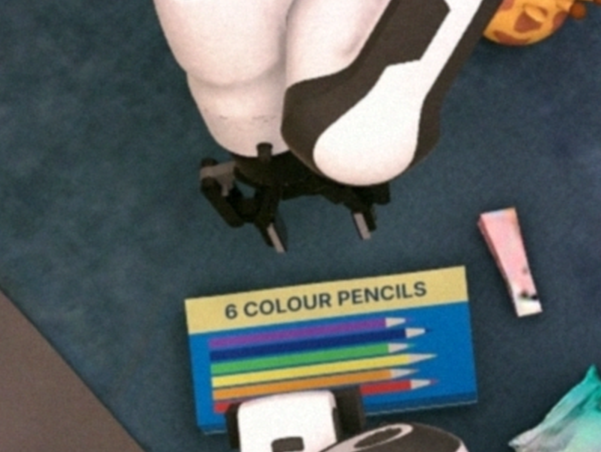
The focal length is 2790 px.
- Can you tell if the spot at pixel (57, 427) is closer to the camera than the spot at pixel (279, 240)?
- No
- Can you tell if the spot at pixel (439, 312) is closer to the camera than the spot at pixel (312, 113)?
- No
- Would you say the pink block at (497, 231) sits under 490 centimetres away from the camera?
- Yes
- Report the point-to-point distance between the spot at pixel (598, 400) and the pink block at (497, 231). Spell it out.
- Fifteen centimetres
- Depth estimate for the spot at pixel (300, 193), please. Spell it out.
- Two hundred centimetres
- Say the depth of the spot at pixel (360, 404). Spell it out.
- One hundred eighty-seven centimetres
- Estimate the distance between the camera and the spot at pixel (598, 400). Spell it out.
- Two hundred eight centimetres
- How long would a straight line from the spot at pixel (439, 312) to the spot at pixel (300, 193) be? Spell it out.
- Sixteen centimetres
